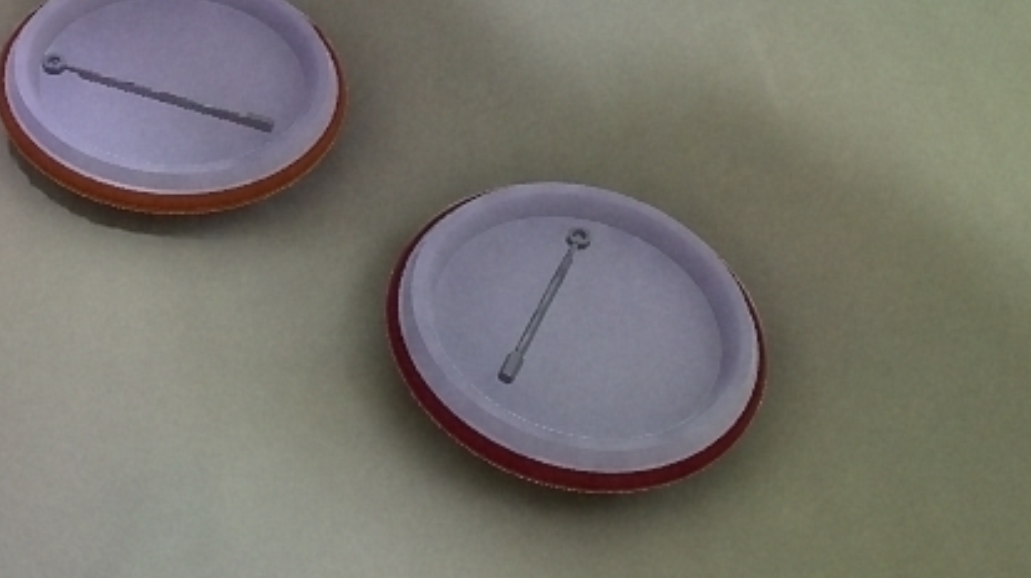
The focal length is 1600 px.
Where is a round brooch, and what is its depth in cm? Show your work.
Position in the image: (579, 325)
Edge pixels: (403, 251), (749, 424)
Apparent span = √((749 - 403)² + (424 - 251)²) = 387 px
Physical span ≈ 5.0 cm
Distance from the camera = focal length × physical span / apparent span = 1600 × 5.0 / 387 = 20.7 cm
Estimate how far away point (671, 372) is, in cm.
20.6
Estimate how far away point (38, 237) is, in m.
0.215
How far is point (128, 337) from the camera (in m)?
0.205
